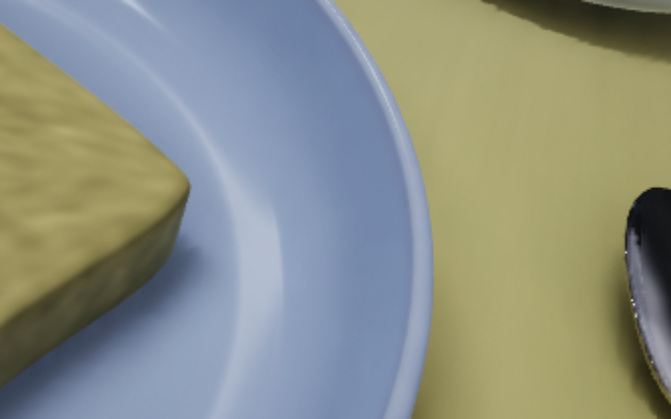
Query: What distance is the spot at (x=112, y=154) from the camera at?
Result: The spot at (x=112, y=154) has a depth from the camera of 13.6 cm.
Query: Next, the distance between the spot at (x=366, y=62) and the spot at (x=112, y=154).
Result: The spot at (x=112, y=154) lies at a distance from the spot at (x=366, y=62) of about 4.6 cm.
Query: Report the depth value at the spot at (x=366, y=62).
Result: The photo places the spot at (x=366, y=62) at a depth of 15.4 cm.
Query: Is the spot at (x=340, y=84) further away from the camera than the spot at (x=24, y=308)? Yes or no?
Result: Yes
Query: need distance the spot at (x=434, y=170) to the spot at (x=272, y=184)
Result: The actual distance between the spot at (x=434, y=170) and the spot at (x=272, y=184) is close to 4.7 cm.
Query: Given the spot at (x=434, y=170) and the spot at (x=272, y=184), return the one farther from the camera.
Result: Between the spot at (x=272, y=184) and the spot at (x=434, y=170), the one that lies farther from the camera is the spot at (x=434, y=170).
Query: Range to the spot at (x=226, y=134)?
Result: The spot at (x=226, y=134) appears at a camera distance of 17.2 cm.
